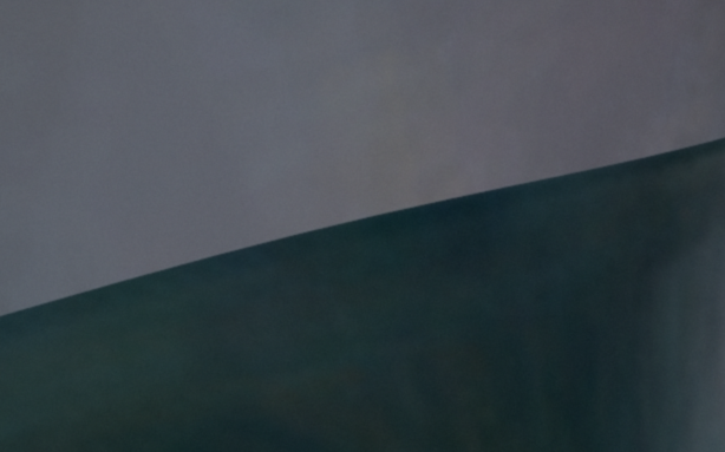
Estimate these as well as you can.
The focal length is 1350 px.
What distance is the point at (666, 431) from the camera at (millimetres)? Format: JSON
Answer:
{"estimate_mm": 83}
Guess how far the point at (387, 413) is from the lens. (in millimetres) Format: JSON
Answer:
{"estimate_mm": 63}
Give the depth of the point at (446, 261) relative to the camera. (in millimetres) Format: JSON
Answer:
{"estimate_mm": 64}
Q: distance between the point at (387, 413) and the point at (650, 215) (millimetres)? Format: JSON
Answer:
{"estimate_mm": 23}
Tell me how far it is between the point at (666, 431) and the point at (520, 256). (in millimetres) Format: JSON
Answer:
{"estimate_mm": 21}
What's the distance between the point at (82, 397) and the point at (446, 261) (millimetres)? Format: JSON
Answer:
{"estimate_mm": 20}
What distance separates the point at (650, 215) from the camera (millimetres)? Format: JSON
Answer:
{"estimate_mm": 78}
